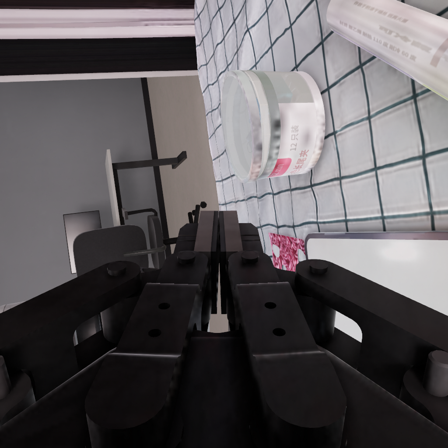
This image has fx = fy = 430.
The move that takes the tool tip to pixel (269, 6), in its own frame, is 5.2 centimetres to the right, 10.3 centimetres up and 35.0 centimetres forward.
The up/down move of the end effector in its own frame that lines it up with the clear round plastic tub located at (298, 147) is 1.5 centimetres down.
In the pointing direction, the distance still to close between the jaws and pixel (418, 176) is 11.9 centimetres.
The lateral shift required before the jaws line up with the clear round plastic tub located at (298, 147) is 6.8 centimetres to the right.
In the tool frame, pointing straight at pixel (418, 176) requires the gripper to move down.
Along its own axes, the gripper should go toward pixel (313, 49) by 8.2 centimetres to the right and 6.3 centimetres up.
